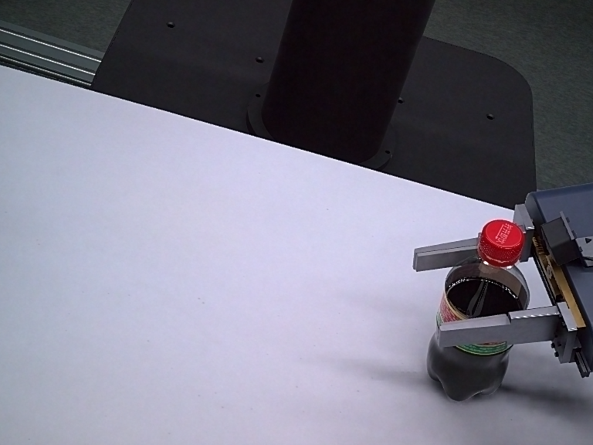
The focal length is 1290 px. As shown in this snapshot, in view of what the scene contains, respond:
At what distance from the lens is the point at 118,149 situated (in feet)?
3.623

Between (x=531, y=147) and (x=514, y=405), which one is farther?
(x=531, y=147)

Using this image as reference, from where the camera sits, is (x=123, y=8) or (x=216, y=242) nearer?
(x=216, y=242)

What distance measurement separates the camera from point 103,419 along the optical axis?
894 millimetres

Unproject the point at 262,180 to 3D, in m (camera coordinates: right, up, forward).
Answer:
(-0.029, 0.037, 1.121)

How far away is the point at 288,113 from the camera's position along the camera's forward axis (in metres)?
1.545

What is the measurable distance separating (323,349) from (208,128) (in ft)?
0.864

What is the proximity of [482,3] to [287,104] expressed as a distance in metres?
1.358

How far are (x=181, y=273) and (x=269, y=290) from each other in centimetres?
7.1

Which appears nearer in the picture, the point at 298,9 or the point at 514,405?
the point at 514,405

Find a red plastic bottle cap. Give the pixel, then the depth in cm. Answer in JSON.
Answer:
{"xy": [501, 235], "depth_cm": 88.6}

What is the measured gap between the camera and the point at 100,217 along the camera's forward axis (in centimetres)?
103.9

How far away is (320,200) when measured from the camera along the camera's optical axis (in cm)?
112.1

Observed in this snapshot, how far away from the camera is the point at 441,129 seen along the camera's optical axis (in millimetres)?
1701

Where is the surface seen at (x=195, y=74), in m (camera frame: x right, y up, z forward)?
(-0.129, 0.190, 1.657)

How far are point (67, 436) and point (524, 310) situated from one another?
0.326 meters

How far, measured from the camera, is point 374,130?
5.111ft

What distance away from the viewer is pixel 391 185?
3.804ft
